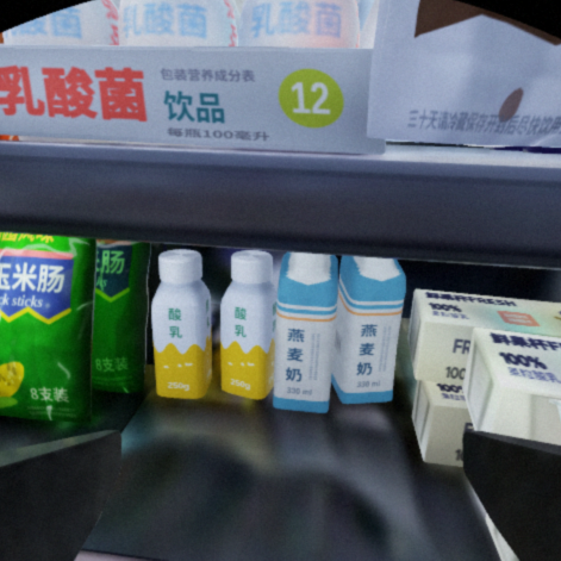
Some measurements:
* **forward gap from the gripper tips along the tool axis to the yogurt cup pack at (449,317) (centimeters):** 21.8
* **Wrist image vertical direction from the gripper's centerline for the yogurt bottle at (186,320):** up
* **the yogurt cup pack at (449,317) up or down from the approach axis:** up
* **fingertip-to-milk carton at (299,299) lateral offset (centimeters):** 1.6 right
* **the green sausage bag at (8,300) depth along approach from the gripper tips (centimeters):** 22.4
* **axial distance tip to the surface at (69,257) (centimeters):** 22.7
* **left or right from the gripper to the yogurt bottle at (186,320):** left
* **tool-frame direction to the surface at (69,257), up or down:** up
